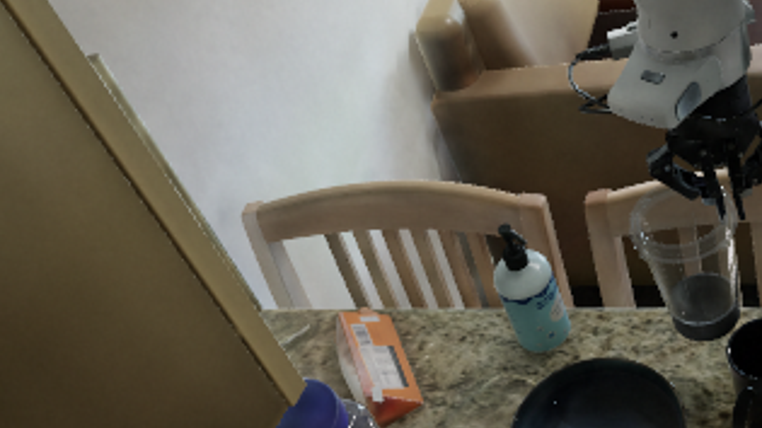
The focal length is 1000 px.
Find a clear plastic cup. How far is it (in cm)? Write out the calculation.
Location: (695, 235)
Edge pixels: (648, 263), (735, 260)
Apparent span = sqrt((735 - 648)^2 + (263 - 260)^2) = 87 px
Actual span ≈ 8.6 cm
Depth = focal length * actual span / apparent span = 1000 * 8.6 / 87 = 98.9 cm
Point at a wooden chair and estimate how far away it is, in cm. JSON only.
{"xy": [453, 206], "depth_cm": 135.8}
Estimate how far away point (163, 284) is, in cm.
51.1
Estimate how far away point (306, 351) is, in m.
1.31
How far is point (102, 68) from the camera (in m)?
0.50
